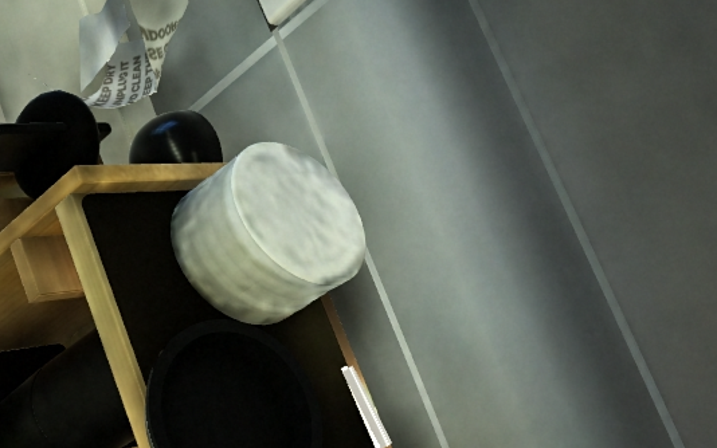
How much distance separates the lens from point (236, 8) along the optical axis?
57.4 cm

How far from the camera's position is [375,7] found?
51.7 cm

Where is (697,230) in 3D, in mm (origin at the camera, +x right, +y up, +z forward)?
(124, -2, 425)

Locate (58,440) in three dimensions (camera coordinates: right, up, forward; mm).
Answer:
(-138, -100, 528)

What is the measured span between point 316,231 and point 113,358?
0.307 ft

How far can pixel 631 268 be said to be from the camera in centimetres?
44.3

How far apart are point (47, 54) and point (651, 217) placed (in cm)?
36.2

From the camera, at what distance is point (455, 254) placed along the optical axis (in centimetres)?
49.5

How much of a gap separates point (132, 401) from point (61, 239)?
0.088m

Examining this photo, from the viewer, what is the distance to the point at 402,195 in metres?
0.513

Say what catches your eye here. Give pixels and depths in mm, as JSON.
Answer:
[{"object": "white round container", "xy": [263, 219], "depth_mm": 440}, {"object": "black round dish", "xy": [255, 421], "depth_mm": 442}]

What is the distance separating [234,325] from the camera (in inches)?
17.45

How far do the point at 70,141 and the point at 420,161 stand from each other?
0.491 feet

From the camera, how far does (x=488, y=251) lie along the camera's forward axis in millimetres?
485

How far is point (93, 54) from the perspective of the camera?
1.842 ft
